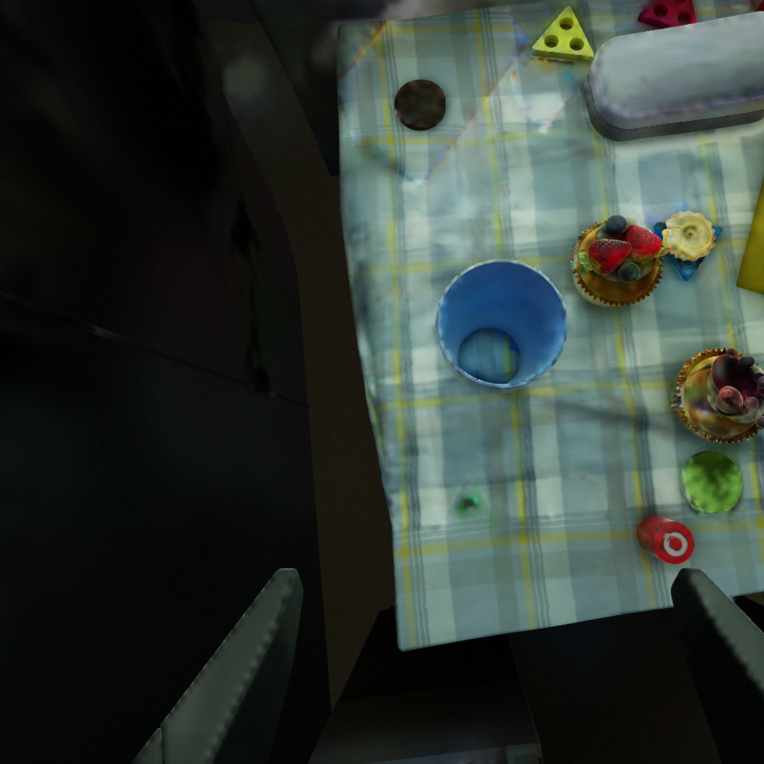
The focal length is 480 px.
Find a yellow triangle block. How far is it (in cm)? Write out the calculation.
Pixel: (558, 32)
Edges: (561, 58), (567, 6)
Size in the image = sqrt((567 - 561)**2 + (58 - 6)**2) = 52 px
True size ~ 4.8 cm
Distance from the camera = focal length * true size / size in the image = 480 * 4.8 / 52 = 44.3 cm
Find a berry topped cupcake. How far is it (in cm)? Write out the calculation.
Pixel: (718, 396)
Edges: (701, 436), (752, 357)
Size in the image = sqrt((752 - 701)**2 + (436 - 357)**2) = 94 px
True size ~ 6.3 cm
Distance from the camera = focal length * true size / size in the image = 480 * 6.3 / 94 = 32.2 cm
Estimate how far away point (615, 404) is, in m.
0.366
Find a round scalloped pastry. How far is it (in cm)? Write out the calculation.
Pixel: (687, 236)
Edges: (662, 231), (713, 241)
Size in the image = sqrt((713 - 662)**2 + (241 - 231)**2) = 52 px
True size ~ 4.0 cm
Distance from the camera = focal length * true size / size in the image = 480 * 4.0 / 52 = 36.9 cm
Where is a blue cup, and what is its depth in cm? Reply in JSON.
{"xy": [493, 283], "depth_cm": 31.2}
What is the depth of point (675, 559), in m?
0.327
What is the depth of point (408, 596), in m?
0.355
